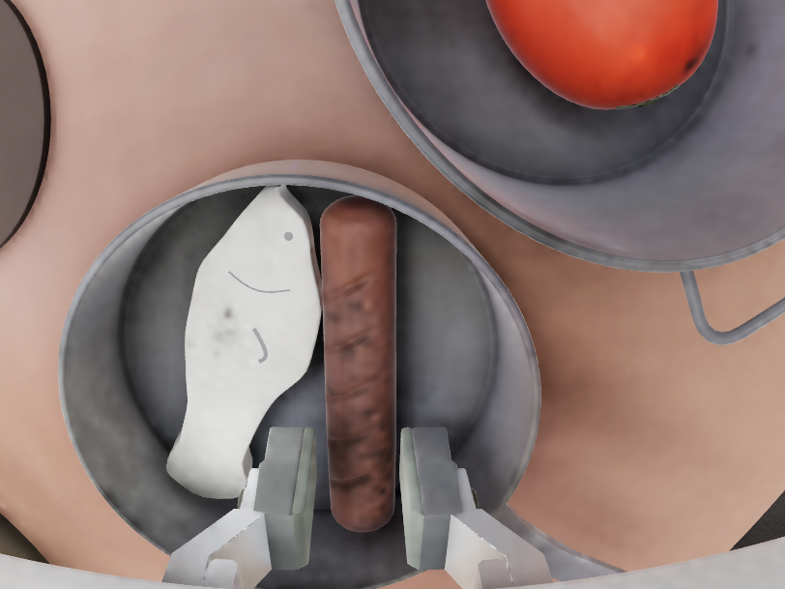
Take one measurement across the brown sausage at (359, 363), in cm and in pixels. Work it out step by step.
Physical span ≈ 1.9 cm
Endpoints: (325, 363), (396, 363)
Span in the image = 396 - 325 = 71 px
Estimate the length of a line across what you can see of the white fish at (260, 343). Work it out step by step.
Physical span ≈ 3.4 cm
Endpoints: (185, 329), (312, 354)
Span in the image = √((312 - 185)² + (354 - 329)²) = 129 px
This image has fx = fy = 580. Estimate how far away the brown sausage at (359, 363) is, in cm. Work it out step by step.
Distance = focal length × physical span / span in the image = 580 × 1.9 / 71 = 15.5 cm
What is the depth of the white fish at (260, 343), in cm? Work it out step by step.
Distance = focal length × physical span / span in the image = 580 × 3.4 / 129 = 15.3 cm
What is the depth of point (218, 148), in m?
0.156
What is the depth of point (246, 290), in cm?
14.7
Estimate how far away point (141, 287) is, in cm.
16.0
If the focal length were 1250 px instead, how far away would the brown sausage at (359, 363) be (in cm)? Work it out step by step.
Distance = focal length × physical span / span in the image = 1250 × 1.9 / 71 = 33.5 cm
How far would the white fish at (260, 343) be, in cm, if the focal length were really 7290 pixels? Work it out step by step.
Distance = focal length × physical span / span in the image = 7290 × 3.4 / 129 = 192.1 cm
